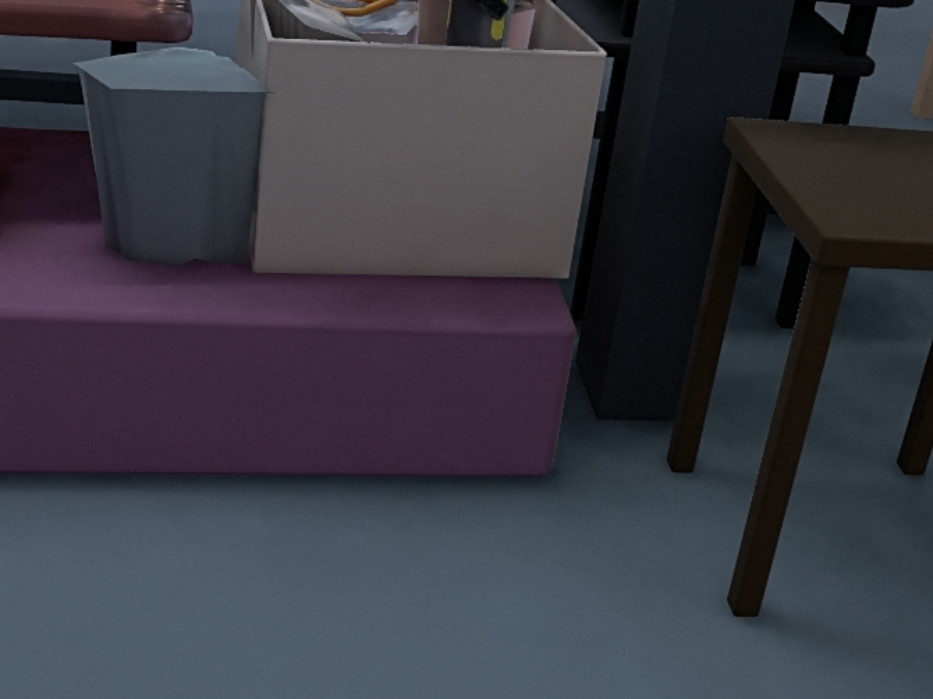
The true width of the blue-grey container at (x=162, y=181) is 0.18 m.
